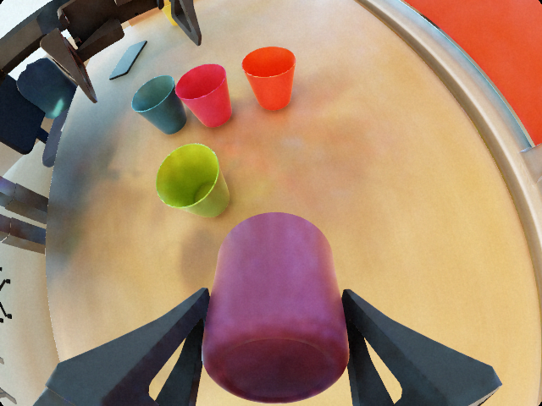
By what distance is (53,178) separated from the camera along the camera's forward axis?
382 mm

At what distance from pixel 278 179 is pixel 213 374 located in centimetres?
26.3

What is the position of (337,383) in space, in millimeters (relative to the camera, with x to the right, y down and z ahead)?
(82, 223, 216)

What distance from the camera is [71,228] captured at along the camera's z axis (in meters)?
0.33

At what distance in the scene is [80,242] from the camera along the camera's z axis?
0.32m

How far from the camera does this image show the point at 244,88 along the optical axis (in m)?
0.37

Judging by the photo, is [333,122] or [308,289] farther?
[333,122]

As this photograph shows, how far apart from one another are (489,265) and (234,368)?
1.252 feet

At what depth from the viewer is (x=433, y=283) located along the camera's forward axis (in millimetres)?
240

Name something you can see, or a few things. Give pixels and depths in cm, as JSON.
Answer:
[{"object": "purple plastic cup", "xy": [256, 340], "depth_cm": 6.2}, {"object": "blue plastic cup", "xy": [154, 93], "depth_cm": 32.3}, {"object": "crimson plastic cup", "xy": [209, 80], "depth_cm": 32.0}, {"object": "green plastic cup", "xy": [196, 174], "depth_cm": 29.4}, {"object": "orange-red plastic cup", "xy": [261, 75], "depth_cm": 33.3}, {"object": "phone", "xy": [126, 65], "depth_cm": 46.2}]

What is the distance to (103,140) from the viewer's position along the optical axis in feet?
1.26

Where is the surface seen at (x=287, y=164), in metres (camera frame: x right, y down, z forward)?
(0.023, -0.053, 0.316)

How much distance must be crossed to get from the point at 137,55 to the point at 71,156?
0.33m

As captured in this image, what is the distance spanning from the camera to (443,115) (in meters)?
0.32

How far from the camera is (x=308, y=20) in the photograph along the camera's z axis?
43.9 centimetres

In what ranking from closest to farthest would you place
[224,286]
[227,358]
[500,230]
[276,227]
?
[227,358] → [224,286] → [276,227] → [500,230]

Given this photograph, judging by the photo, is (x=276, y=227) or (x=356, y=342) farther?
(x=276, y=227)

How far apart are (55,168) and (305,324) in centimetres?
64.5
